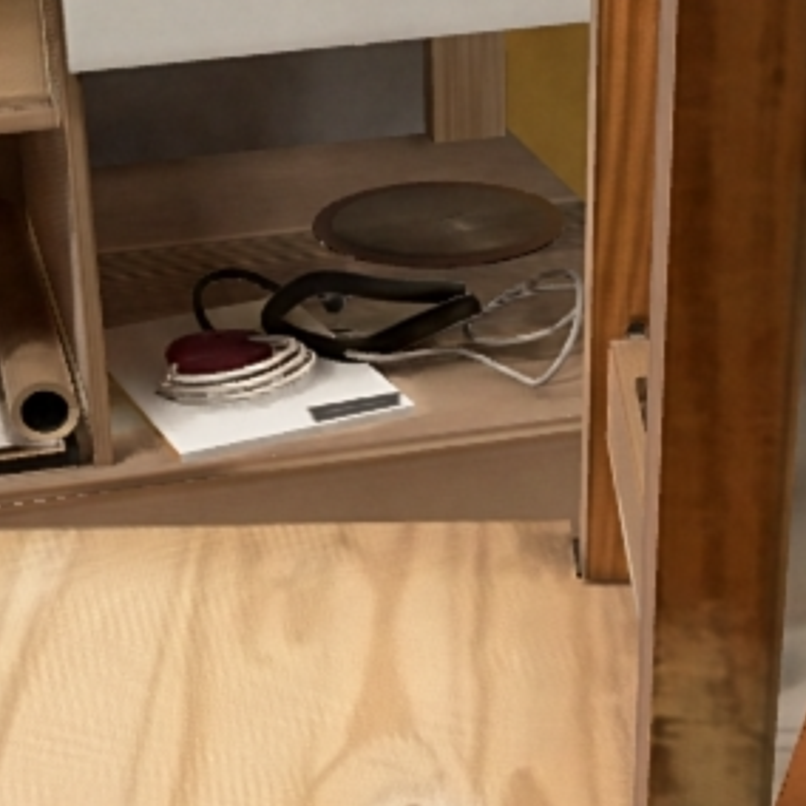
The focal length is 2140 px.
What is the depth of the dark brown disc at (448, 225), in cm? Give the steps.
Real span ≈ 24.8 cm
Opposite edges: (312, 225), (564, 225)
Span in the image = 564 - 312 = 252 px
Depth = focal length × real span / span in the image = 2140 × 24.8 / 252 = 210.6 cm
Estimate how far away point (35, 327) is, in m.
1.722
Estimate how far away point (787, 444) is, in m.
0.666
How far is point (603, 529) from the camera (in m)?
1.022
